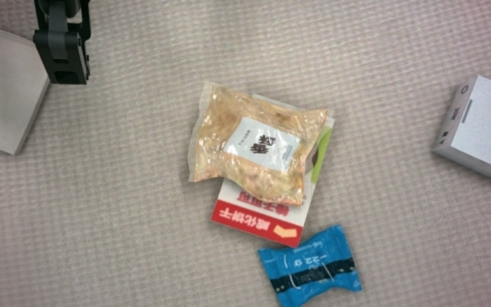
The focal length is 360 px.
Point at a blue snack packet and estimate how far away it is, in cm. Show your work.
Pixel: (316, 275)
Opposite edges: (271, 282), (352, 256)
Apparent span = √((352 − 271)² + (282 − 256)²) = 85 px
Real span ≈ 9.9 cm
Distance = focal length × real span / apparent span = 360 × 9.9 / 85 = 41.9 cm
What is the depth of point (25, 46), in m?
0.446
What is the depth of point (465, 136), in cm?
40.6
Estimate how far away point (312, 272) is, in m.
0.403
